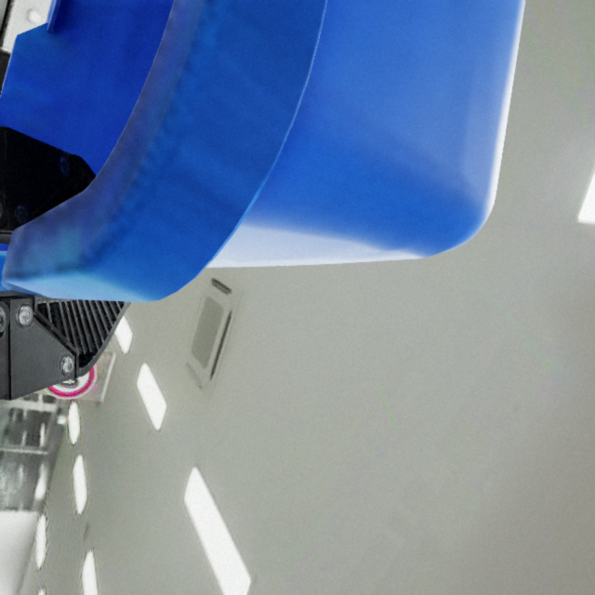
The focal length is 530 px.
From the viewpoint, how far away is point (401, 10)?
3.02 inches

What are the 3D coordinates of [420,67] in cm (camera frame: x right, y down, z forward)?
(1.9, -3.6, 8.2)

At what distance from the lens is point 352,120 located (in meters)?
0.072

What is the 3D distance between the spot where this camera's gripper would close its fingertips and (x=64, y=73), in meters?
0.114

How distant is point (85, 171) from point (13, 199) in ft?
0.118

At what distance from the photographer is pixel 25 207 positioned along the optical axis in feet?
0.415

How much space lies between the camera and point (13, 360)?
123 mm

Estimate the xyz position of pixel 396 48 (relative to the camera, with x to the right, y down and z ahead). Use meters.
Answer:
(0.014, -0.036, 0.077)

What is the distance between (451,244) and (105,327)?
0.114 m

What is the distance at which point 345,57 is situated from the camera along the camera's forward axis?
69mm

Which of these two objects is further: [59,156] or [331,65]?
[59,156]

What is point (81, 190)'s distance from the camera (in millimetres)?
156

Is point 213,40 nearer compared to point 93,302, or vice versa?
point 213,40

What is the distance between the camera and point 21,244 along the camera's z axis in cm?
8.8

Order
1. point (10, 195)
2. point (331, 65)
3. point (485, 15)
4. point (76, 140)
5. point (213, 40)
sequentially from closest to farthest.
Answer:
point (213, 40) → point (331, 65) → point (485, 15) → point (10, 195) → point (76, 140)

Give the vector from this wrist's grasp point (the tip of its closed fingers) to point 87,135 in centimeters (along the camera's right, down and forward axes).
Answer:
(-2.6, -6.5, 5.6)

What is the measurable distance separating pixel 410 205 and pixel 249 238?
0.029 metres

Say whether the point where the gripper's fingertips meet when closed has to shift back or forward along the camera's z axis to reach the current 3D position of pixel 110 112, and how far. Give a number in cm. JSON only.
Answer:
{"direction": "forward", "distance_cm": 6.1}

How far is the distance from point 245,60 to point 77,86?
23.8 centimetres

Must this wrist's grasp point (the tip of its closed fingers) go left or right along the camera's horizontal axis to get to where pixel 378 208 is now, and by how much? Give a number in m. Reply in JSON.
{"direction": "right", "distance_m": 0.085}

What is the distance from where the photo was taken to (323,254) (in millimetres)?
112

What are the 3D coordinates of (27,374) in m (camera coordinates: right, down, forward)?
(-0.066, 0.019, 0.129)

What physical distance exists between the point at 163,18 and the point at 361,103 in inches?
9.29

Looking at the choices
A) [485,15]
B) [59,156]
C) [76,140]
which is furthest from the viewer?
[76,140]

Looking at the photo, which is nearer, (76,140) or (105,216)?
(105,216)

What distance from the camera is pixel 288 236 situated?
9.0cm
